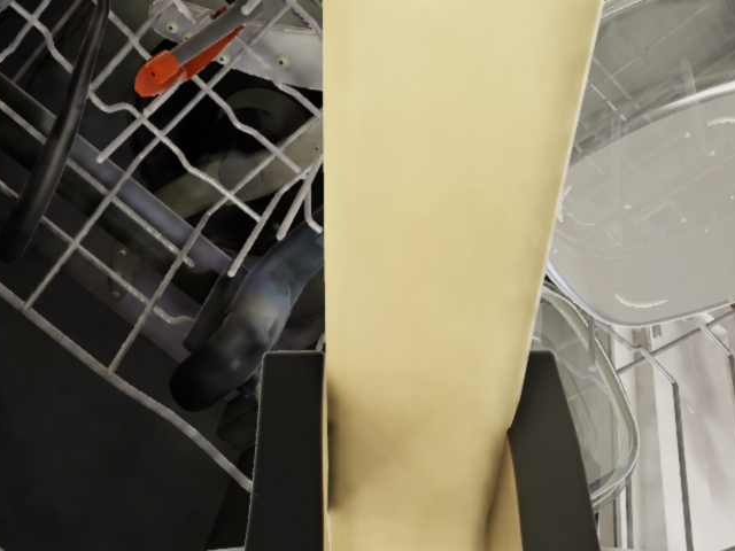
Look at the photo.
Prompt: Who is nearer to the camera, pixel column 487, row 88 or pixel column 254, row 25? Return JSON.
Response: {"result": "pixel column 487, row 88"}

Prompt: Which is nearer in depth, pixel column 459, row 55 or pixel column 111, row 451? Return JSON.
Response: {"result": "pixel column 459, row 55"}

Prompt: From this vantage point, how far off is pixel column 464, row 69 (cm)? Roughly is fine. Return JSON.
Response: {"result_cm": 8}

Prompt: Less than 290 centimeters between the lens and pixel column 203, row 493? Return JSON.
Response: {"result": true}

